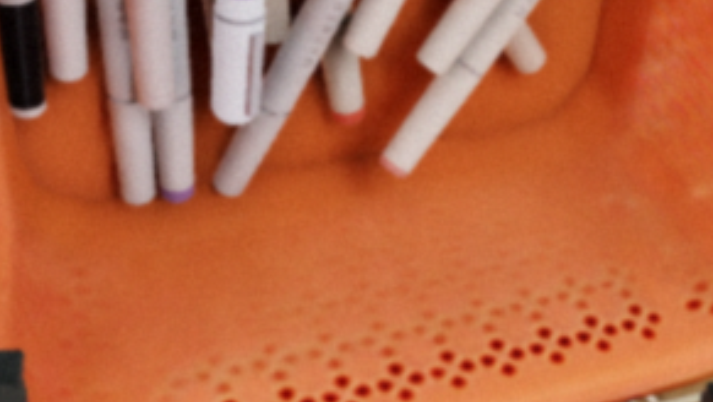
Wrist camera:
The image puts the surface at [155, 57] at a depth of 0.34 m.
The surface at [312, 170] is at a depth of 0.41 m.
The estimated depth of the surface at [91, 204] from the camera is 0.39 m.
Taking depth into account, the surface at [557, 60] and the surface at [91, 204] are 0.16 m apart.
The estimated distance from the surface at [155, 57] to the surface at [312, 170] is 0.08 m.
Measured from the camera, the surface at [557, 60] is 0.42 m away.
Taking depth into account, the surface at [94, 163] and the surface at [241, 248] are 0.05 m apart.
